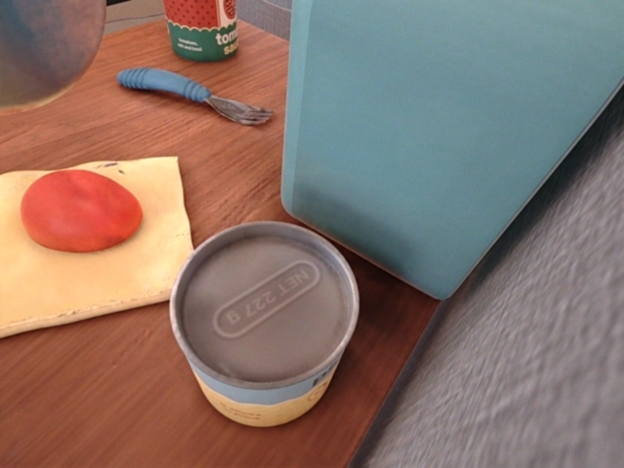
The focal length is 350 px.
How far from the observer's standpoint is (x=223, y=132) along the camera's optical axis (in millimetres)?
272

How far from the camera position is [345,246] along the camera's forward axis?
18.7cm

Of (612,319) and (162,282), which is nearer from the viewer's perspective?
(612,319)

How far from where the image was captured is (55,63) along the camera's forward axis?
143 mm

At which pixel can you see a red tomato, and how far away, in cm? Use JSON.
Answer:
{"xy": [75, 209], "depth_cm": 17.2}

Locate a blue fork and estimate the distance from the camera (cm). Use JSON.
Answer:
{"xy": [173, 81], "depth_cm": 27.8}

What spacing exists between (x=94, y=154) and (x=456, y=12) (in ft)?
0.783

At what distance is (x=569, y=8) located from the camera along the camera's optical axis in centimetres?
8.6

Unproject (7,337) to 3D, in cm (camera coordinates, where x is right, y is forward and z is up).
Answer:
(-13.8, 15.9, -4.7)

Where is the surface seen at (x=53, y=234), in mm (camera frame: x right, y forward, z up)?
(-128, 174, 0)

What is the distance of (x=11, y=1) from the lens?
0.400 ft

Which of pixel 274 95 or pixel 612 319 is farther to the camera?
pixel 274 95

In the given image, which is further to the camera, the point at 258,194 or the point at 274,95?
the point at 274,95

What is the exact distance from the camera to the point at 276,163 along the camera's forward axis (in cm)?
25.5

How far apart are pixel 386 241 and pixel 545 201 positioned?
63 mm

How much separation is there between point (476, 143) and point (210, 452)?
15.0 cm

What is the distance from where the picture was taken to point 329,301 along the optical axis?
133 mm

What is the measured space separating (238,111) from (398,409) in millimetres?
241

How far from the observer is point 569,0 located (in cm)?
8.6
